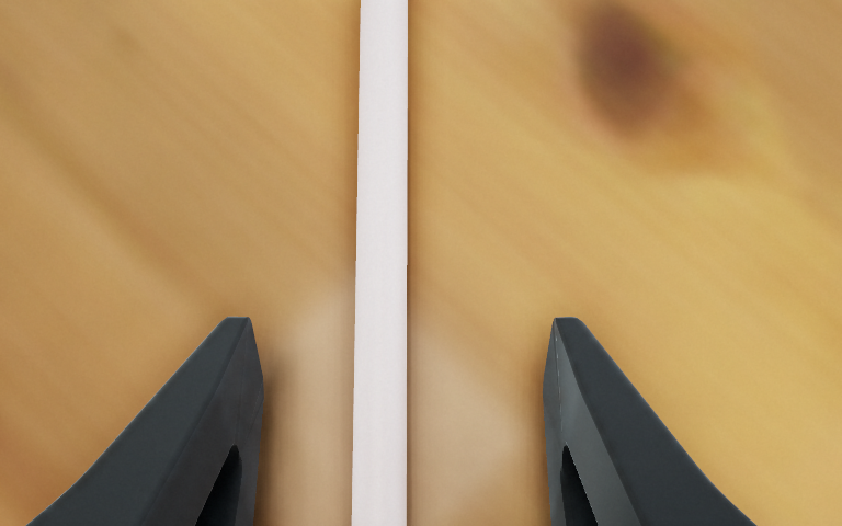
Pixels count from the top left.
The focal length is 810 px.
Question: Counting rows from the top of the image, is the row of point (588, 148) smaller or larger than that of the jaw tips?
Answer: Smaller

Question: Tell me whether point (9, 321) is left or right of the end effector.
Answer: Left

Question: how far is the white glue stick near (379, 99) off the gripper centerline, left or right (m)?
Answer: Left: 0.004 meters

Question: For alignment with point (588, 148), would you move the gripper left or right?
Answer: Right

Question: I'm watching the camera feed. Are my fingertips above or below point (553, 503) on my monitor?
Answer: Above

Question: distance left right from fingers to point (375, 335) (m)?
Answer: Left: 0.004 meters

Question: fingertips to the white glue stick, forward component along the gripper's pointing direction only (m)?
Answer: Around 0.035 meters

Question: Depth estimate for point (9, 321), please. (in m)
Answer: Around 0.117 meters

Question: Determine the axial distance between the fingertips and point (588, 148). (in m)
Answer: Around 0.035 meters

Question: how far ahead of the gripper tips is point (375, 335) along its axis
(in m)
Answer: Around 0.006 meters

